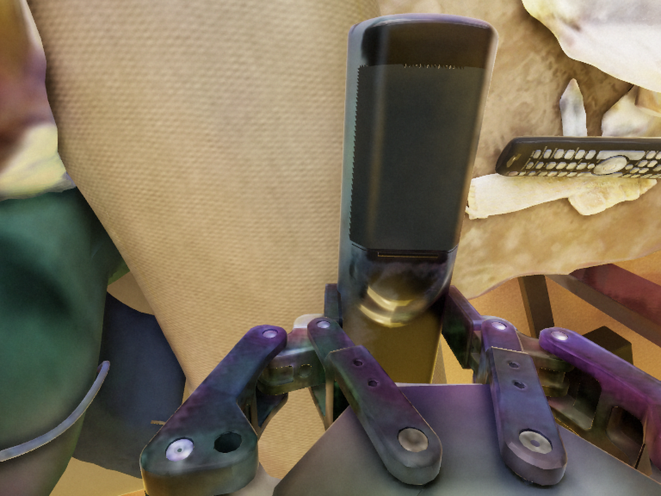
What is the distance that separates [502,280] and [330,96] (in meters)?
0.326

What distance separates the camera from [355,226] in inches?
5.29

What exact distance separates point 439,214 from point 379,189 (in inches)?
0.94

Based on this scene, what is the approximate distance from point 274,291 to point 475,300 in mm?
1030

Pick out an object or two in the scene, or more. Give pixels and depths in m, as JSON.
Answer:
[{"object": "black remote control", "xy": [641, 157], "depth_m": 0.324}]

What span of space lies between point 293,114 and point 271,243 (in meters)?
0.074

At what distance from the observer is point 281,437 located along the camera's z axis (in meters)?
0.284

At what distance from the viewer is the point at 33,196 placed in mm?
258

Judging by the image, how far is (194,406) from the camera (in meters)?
0.085

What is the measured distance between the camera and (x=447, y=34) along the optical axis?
10.4 centimetres

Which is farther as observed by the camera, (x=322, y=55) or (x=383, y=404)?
(x=322, y=55)

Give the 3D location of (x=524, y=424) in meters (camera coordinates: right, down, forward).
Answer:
(0.042, 0.039, 0.076)

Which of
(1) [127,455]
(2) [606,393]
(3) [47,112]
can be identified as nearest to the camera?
(2) [606,393]

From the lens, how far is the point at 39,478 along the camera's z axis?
0.174m

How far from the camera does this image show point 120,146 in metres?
0.193

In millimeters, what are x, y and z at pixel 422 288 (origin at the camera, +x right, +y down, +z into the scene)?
(37, 16, 139)

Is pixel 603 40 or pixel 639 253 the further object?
pixel 639 253

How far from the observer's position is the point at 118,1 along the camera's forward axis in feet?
0.518
